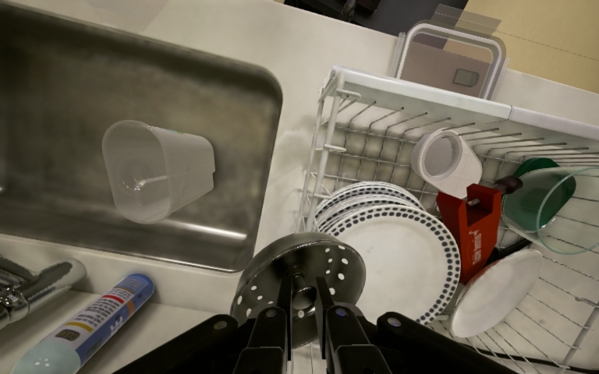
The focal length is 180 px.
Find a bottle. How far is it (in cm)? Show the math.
Position in the image: (90, 322)
Edge pixels: (72, 316), (98, 349)
Apparent size = √((98 − 72)² + (349 − 316)²) = 42 px
Real size ≈ 6.6 cm
Depth = focal length × real size ÷ apparent size = 180 × 6.6 ÷ 42 = 28.3 cm
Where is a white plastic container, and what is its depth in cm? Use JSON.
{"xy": [441, 164], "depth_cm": 35.1}
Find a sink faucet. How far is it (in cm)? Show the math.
Position in the image: (44, 289)
Edge pixels: (41, 268), (58, 296)
Apparent size = √((58 − 41)² + (296 − 268)²) = 33 px
Real size ≈ 5.9 cm
Depth = focal length × real size ÷ apparent size = 180 × 5.9 ÷ 33 = 32.2 cm
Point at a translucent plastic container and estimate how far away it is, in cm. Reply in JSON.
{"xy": [163, 187], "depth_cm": 39.1}
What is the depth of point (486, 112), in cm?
20.9
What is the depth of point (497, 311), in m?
0.41
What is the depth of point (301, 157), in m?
0.35
